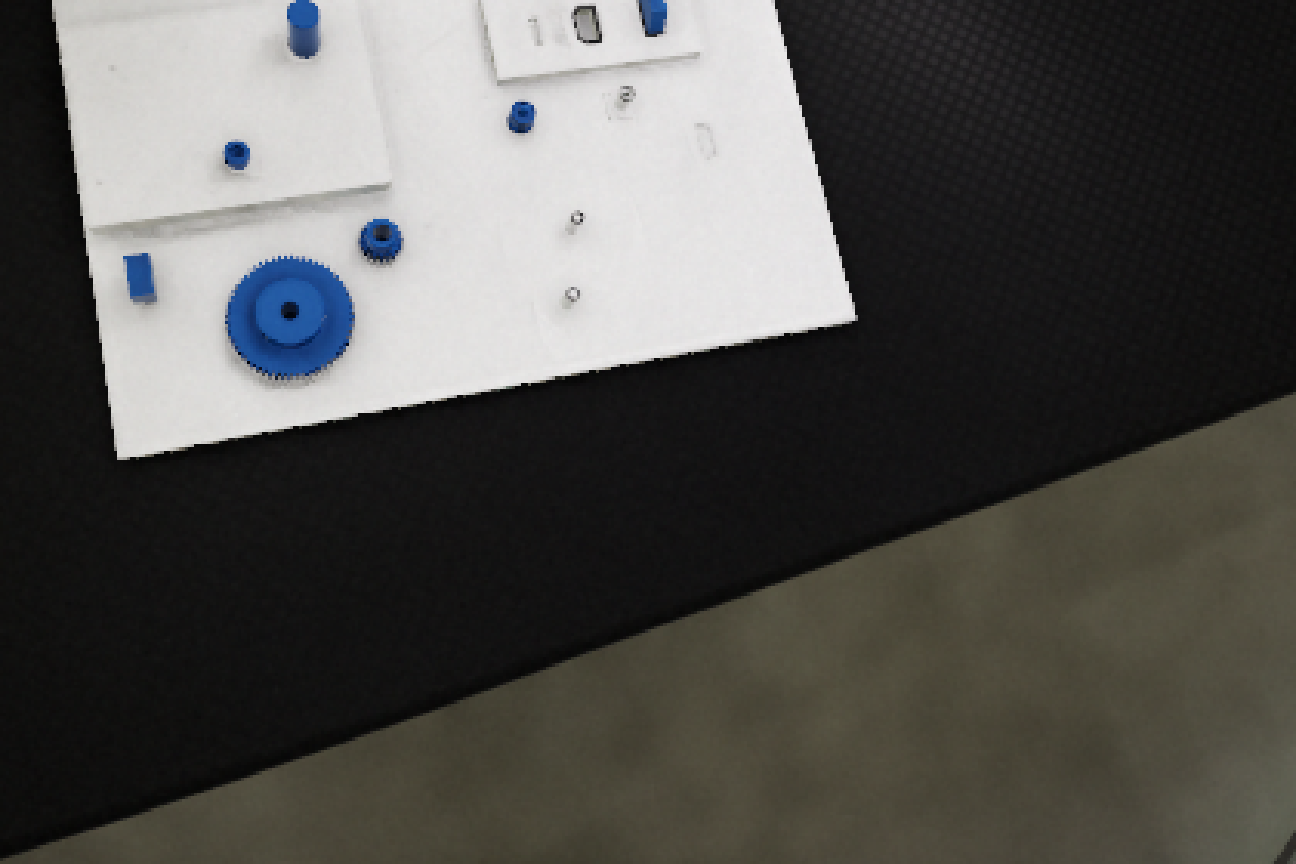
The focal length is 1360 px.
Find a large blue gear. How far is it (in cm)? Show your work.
Position in the image: (297, 337)
Opposite edges: (234, 346), (346, 290)
Apparent size = √((346 - 234)² + (346 - 290)²) = 125 px
Actual size ≈ 6.0 cm
Distance from the camera = focal length × actual size / apparent size = 1360 × 6.0 / 125 = 65.3 cm
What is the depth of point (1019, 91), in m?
0.794
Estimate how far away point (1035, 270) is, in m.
0.767
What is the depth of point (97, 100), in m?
0.676
